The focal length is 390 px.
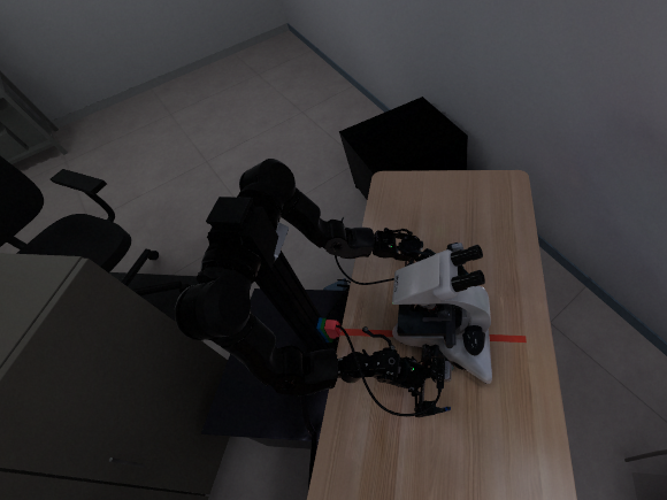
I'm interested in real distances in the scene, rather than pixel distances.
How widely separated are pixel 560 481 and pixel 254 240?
2.769ft

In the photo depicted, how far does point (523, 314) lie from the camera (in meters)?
1.039

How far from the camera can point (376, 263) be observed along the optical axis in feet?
4.170

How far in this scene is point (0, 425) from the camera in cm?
102.2

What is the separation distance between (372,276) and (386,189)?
378 millimetres

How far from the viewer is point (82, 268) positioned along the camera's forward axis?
1151 mm

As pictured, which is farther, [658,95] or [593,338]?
[593,338]

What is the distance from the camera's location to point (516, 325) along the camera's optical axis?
1028 mm

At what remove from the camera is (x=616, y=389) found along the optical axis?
58.27 inches

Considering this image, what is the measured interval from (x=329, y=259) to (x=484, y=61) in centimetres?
131.2

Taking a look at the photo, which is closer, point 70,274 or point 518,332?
point 518,332

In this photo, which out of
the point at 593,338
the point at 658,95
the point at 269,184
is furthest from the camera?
the point at 593,338

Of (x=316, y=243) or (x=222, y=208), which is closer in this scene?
(x=222, y=208)

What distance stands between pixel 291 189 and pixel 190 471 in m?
1.227

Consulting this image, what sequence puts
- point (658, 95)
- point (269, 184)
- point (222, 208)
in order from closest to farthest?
point (222, 208) < point (269, 184) < point (658, 95)

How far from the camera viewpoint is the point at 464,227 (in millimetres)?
1258

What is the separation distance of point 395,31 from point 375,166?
89.0 cm

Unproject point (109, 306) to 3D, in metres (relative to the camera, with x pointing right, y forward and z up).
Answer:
(-0.571, 1.235, -0.140)

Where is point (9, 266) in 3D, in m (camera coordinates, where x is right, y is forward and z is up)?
(-0.785, 1.210, -0.027)

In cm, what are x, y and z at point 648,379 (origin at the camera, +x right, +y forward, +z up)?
(136.1, 145.8, -56.3)

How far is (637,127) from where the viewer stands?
1.063m

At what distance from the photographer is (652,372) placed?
146.4 centimetres

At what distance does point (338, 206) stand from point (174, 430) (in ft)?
4.668
